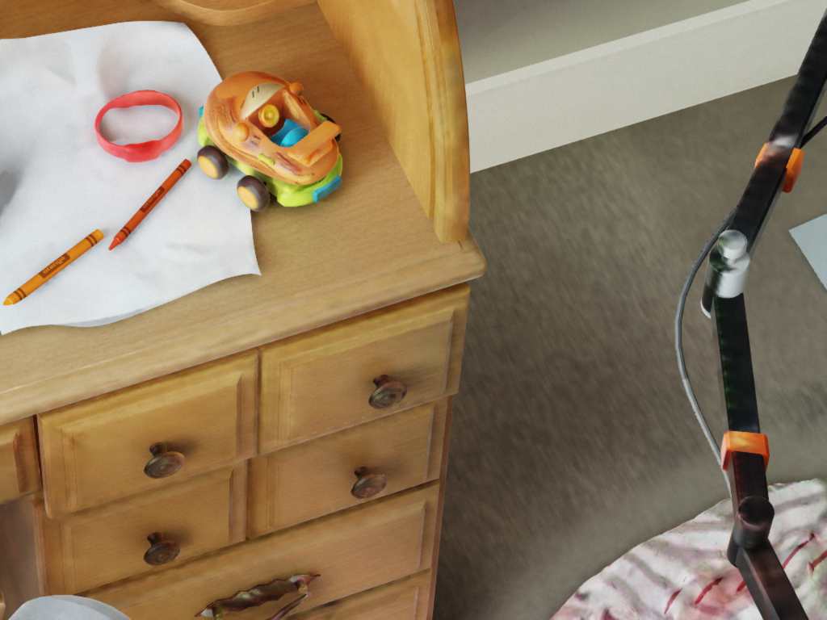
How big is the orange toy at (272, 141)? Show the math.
Real size ≈ 11.3 cm
Opposite edges: (198, 141), (338, 141)
Apparent size = 338 - 198 = 140 px
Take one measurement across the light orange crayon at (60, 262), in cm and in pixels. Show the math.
Real size ≈ 9.7 cm
Opposite edges: (4, 305), (101, 232)
Apparent size = sqrt((101 - 4)^2 + (305 - 232)^2) = 121 px
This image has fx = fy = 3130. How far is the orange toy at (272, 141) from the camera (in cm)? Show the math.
Depth = focal length * real size / apparent size = 3130 * 11.3 / 140 = 252.6 cm
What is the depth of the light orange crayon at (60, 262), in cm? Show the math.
Depth = focal length * real size / apparent size = 3130 * 9.7 / 121 = 250.9 cm
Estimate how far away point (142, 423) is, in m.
2.388
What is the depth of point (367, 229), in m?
2.413
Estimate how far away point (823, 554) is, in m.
3.084
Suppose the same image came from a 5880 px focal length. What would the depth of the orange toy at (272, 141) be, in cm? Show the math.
Depth = focal length * real size / apparent size = 5880 * 11.3 / 140 = 474.6 cm
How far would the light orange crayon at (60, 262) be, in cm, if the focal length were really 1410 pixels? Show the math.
Depth = focal length * real size / apparent size = 1410 * 9.7 / 121 = 113.0 cm
